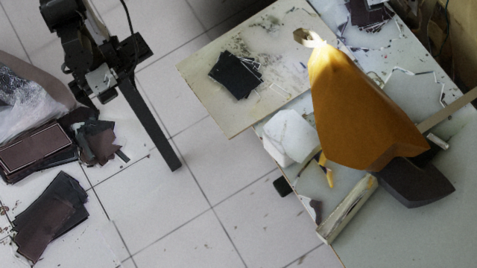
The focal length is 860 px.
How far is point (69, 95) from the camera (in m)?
3.107
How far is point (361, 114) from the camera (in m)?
1.895
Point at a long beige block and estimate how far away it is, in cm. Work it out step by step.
Location: (345, 213)
Edge pixels: (320, 238), (375, 177)
Apparent size = √((375 − 320)² + (238 − 177)²) = 82 px
Actual size ≈ 19.2 cm
Depth = focal length × actual size / apparent size = 860 × 19.2 / 82 = 201.4 cm
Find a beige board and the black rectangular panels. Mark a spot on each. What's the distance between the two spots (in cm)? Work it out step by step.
Beige board: at (247, 38), depth ≈ 225.1 cm
Black rectangular panels: at (237, 73), depth ≈ 219.8 cm
Offset across the image ≈ 9.8 cm
Depth offset = 225.1 − 219.8 = 5.3 cm
Total distance = √(offset across the image² + depth offset²) = √(9.8² + 5.3²) = 11.1 cm
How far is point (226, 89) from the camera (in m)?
2.197
